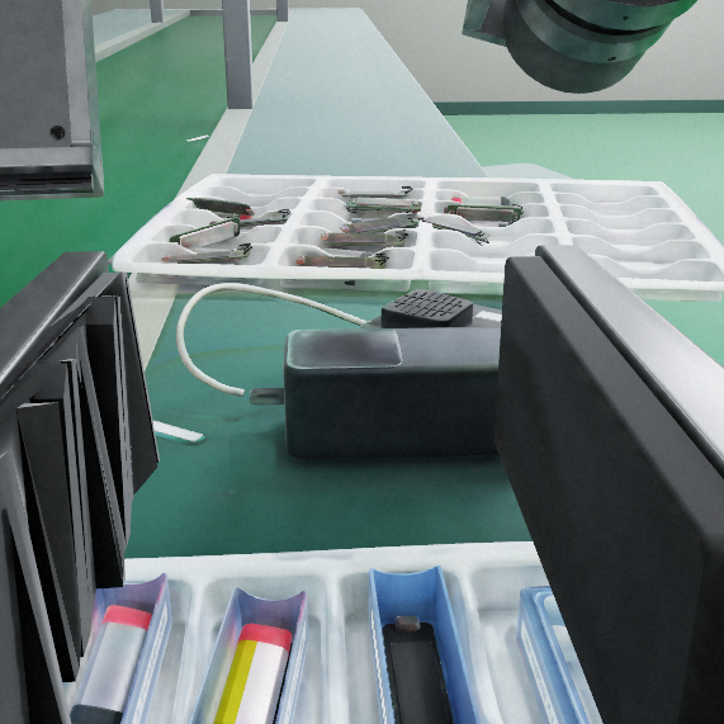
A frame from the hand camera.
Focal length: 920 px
Checking: how far is the power bank at 381,373 from my camera right now in cm? Round it. Reply in plain English.
Answer:
It's 44 cm away.
I'd like to know the distance between the white cable at 180,335 and the unfinished module at 175,260. Answer in cm. Round it. Reply in plain English.
Answer:
It comes to 25 cm.
Give the depth of the blue housing at 401,588 relative to the camera. Answer in cm. Round it. Reply in plain English.
Answer:
34 cm from the camera.
Which is the more faraway one, point 405,84 or the unfinished module at 175,260? Reply in plain English.
Answer:
Point 405,84 is the farther one.
I want the one farther from the camera, the white cable at 180,335 or point 187,171. Reply in plain English.
Answer:
Point 187,171 is farther.
Along the viewing direction, how far away is point 264,136 in cm? Round it. Reply in plain English.
Answer:
Roughly 127 cm.
Compute the depth of point 346,502 in camera coordinates. Answer in cm. Round it. Reply in plain English.
Answer:
About 42 cm from the camera.
